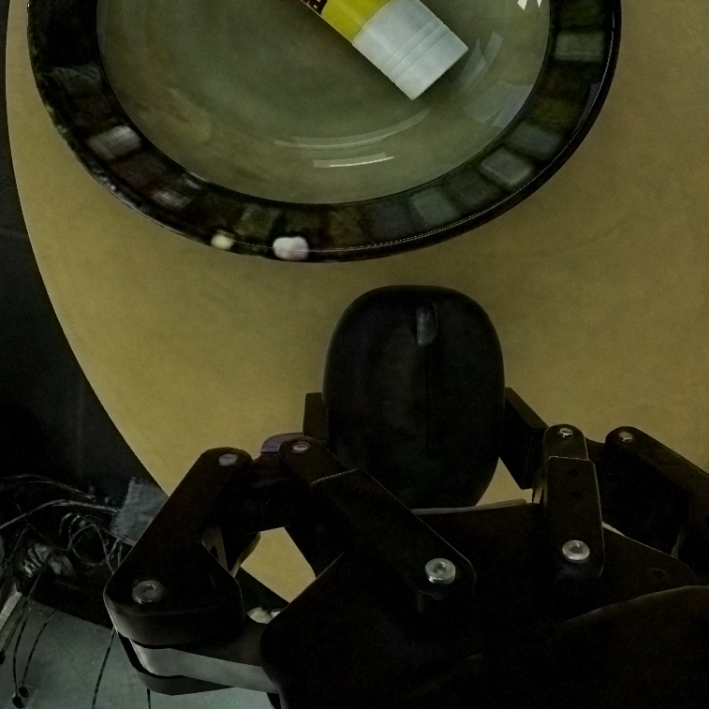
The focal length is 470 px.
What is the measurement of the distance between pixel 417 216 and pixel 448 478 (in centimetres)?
8.2

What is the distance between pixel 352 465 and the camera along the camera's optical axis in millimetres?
143

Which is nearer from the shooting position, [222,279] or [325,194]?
[325,194]

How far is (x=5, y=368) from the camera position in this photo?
3.044 ft

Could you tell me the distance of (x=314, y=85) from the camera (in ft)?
0.524

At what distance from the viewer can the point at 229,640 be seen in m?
0.068

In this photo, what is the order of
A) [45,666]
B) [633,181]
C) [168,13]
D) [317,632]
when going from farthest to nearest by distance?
[45,666] → [633,181] → [168,13] → [317,632]

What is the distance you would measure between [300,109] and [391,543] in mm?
154

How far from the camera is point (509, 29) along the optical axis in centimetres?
13.9

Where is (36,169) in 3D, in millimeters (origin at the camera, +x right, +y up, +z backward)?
(-144, 82, -164)

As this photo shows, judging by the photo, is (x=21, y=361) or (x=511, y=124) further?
(x=21, y=361)

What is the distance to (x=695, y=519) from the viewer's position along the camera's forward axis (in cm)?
7.9

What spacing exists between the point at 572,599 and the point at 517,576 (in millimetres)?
11

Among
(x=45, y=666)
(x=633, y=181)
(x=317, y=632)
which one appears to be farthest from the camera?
(x=45, y=666)

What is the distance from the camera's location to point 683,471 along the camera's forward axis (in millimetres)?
97

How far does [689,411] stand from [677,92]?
18.4cm

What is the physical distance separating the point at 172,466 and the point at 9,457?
3.256ft

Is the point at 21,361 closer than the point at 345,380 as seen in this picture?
No

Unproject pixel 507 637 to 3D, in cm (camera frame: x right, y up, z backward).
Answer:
(2.4, -4.5, -6.2)

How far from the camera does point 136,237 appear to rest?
7.05 inches

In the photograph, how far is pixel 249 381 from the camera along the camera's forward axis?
205mm

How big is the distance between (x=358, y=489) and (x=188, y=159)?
4.72 inches

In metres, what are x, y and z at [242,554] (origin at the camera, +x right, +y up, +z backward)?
(-0.028, -0.051, -0.109)
